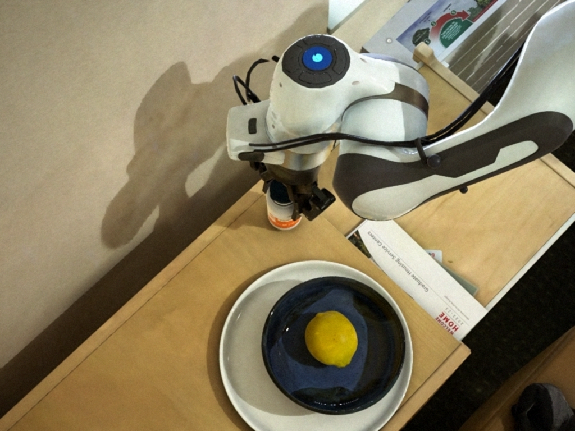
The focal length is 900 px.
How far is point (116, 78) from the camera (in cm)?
102.7
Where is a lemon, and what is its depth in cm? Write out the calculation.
Position in the image: (329, 345)
Edge pixels: (307, 325), (355, 350)
Apparent size = √((355 − 307)² + (350 − 325)²) = 54 px
Real size ≈ 7.2 cm
Distance = focal length × real size / apparent size = 900 × 7.2 / 54 = 120.0 cm
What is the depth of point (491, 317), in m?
1.995
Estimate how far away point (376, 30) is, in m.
1.562
